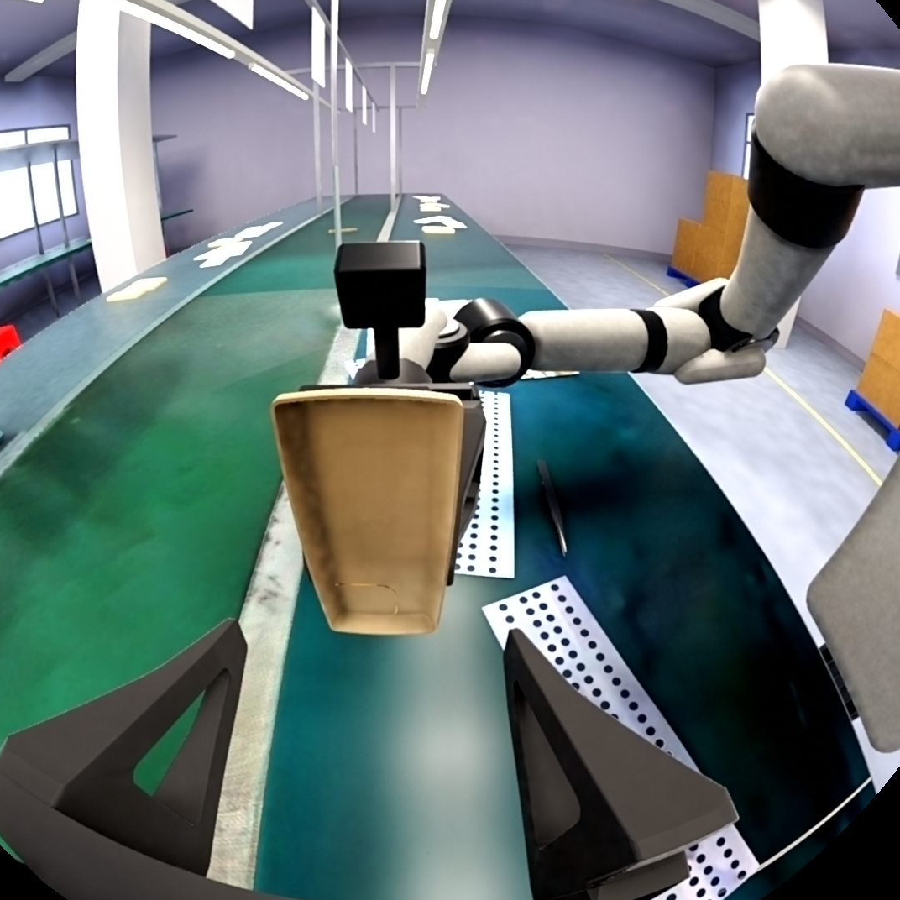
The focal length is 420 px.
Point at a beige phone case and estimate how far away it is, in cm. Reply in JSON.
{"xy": [365, 448], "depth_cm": 13.2}
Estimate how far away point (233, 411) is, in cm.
53.6
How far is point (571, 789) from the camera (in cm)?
6.6
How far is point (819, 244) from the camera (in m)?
0.172
